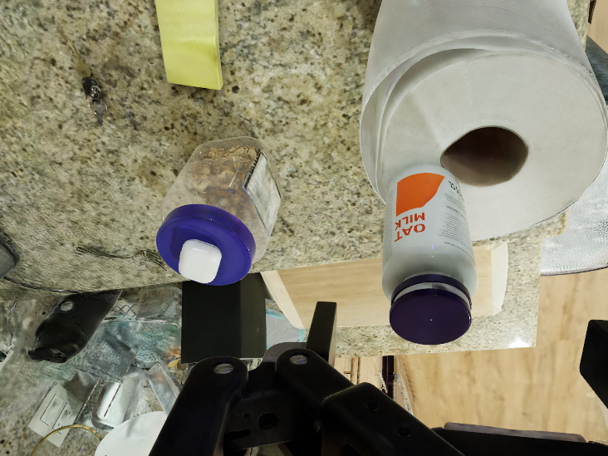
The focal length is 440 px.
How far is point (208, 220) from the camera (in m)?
0.470
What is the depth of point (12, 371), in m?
1.023
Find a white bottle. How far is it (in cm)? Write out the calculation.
Position in the image: (429, 193)
Edge pixels: (383, 234), (470, 237)
Span in the image = √((470 - 383)² + (237 - 234)²) = 87 px
Physical span ≈ 4.6 cm
Depth = focal length · physical span / span in the image = 440 · 4.6 / 87 = 23.3 cm
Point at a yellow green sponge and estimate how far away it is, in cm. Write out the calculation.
Position in the image: (198, 46)
Edge pixels: (161, 46), (219, 42)
Span in the image = √((219 - 161)² + (46 - 42)²) = 58 px
Physical span ≈ 6.8 cm
Depth = focal length · physical span / span in the image = 440 · 6.8 / 58 = 51.6 cm
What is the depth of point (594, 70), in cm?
91.9
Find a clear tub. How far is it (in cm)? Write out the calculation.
Position in the image: (219, 169)
Edge pixels: (182, 168), (278, 211)
Span in the image = √((278 - 182)² + (211 - 168)²) = 105 px
Physical span ≈ 13.2 cm
Depth = focal length · physical span / span in the image = 440 · 13.2 / 105 = 55.3 cm
